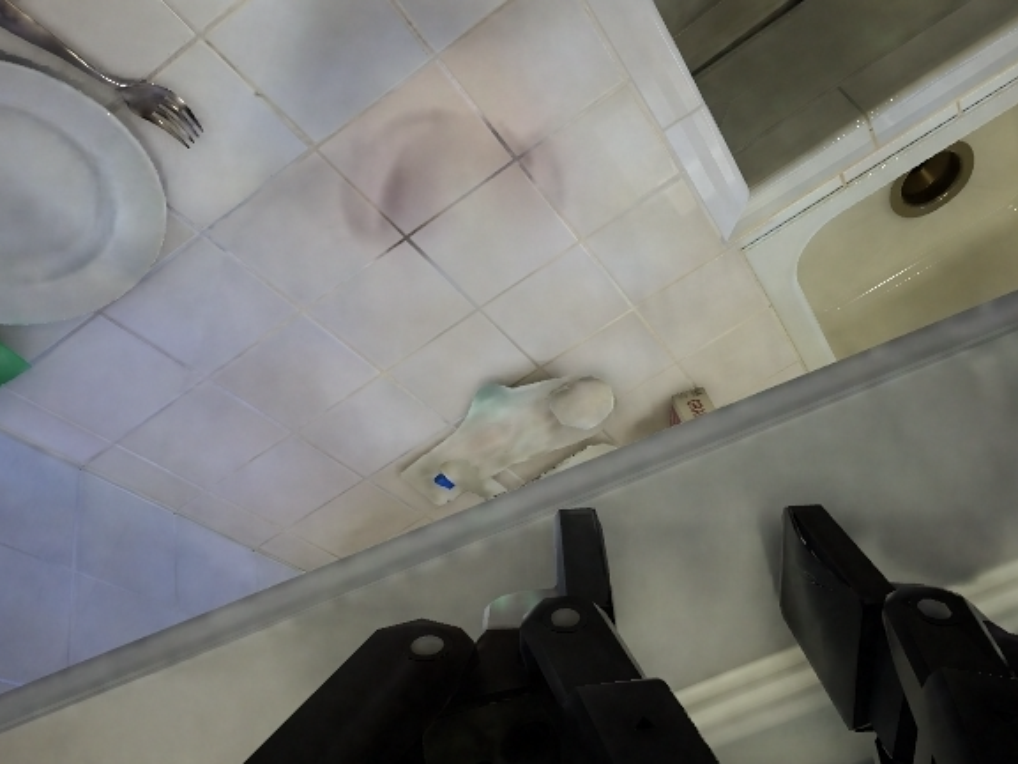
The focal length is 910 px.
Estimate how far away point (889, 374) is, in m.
0.196
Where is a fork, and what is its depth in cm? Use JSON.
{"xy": [145, 92], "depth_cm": 59.7}
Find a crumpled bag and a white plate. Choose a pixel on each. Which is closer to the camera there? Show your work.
Crumpled bag: pixel (442, 476), depth: about 98.0 cm
White plate: pixel (9, 183), depth: about 61.8 cm
Depths: 61.8 < 98.0
Answer: white plate
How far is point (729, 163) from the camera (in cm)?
78.1
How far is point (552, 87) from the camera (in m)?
0.683
